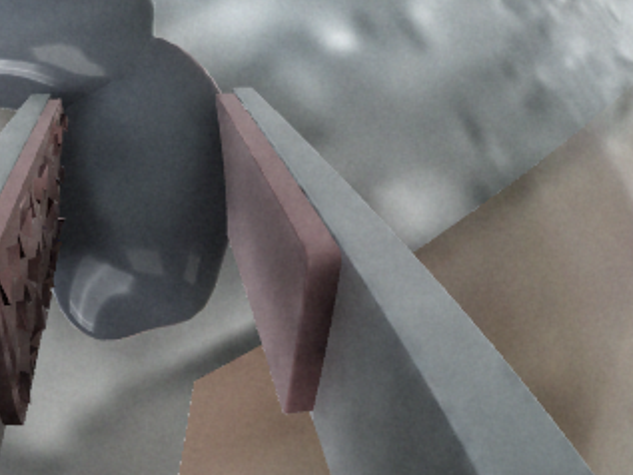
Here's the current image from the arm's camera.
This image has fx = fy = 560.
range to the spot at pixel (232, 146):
7.9 centimetres
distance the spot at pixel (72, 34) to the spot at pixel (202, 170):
3.2 centimetres
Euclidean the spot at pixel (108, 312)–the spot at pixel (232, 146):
3.0 centimetres
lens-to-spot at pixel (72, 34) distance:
8.2 centimetres
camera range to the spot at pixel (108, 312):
7.8 centimetres
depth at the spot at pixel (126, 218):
7.8 centimetres
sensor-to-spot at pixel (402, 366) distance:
3.7 centimetres
